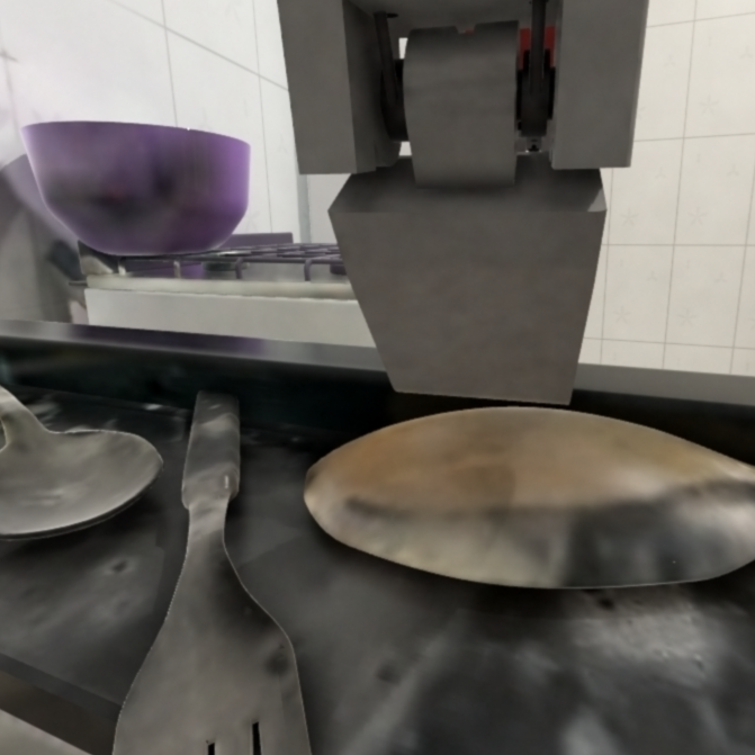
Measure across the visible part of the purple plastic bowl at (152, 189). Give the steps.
Physical span ≈ 18.4 cm
Edges: (130, 255), (135, 122)
Span in pixels = sqrt((135 - 130)^2 + (255 - 122)^2) = 133 px
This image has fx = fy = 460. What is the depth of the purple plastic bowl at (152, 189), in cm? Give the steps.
Depth = focal length * physical span / span in pixels = 460 * 18.4 / 133 = 63.6 cm
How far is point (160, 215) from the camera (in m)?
0.618
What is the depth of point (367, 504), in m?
0.101
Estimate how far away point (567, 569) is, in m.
0.083
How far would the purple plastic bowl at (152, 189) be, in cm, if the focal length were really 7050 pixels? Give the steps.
Depth = focal length * physical span / span in pixels = 7050 * 18.4 / 133 = 975.3 cm
